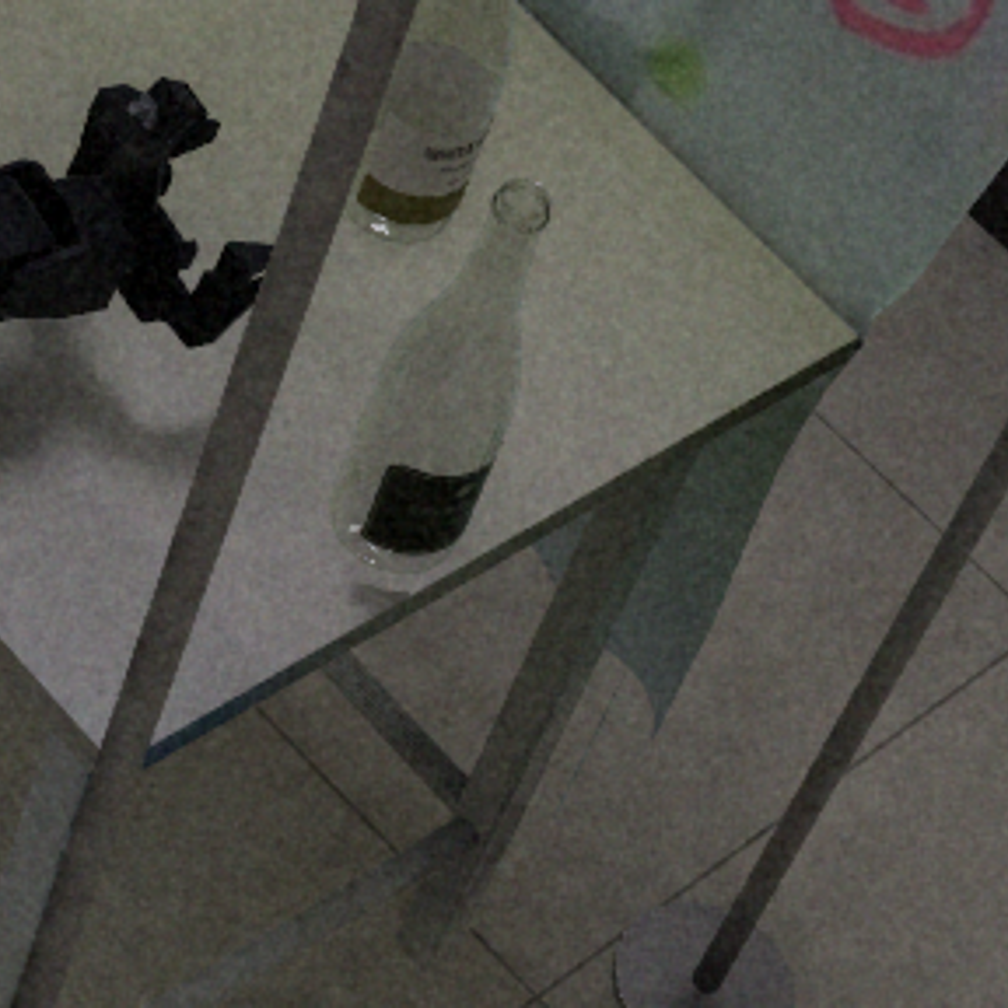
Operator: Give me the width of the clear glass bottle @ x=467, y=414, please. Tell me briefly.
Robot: roughly 0.08m
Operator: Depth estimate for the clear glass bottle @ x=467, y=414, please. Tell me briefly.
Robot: Roughly 2.44m from the viewpoint.
